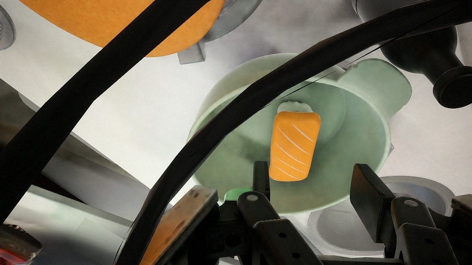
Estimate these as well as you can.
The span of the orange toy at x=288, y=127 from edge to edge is 2.7 cm.
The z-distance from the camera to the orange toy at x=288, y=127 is 19.1 cm.
